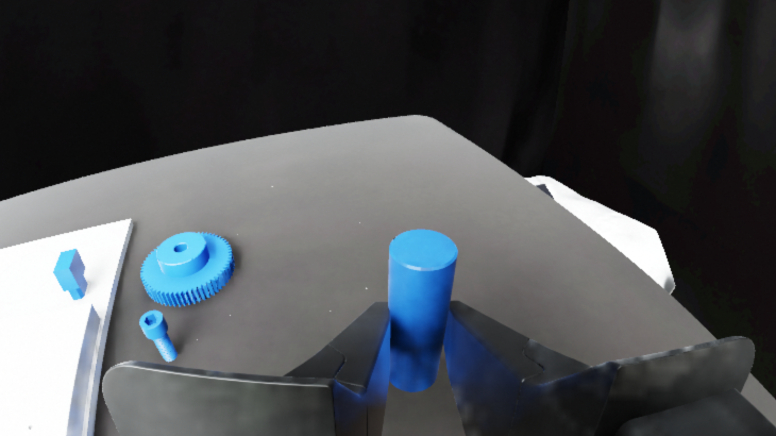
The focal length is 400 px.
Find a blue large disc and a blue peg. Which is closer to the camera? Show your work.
Blue large disc: at (195, 267), depth ≈ 22.0 cm
Blue peg: at (427, 262), depth ≈ 8.8 cm
Depths: 8.8 < 22.0
Closer: blue peg
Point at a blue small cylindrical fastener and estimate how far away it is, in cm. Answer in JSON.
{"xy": [158, 329], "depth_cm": 16.4}
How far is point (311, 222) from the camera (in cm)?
28.5
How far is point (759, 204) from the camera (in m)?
0.49
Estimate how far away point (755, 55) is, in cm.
43.1
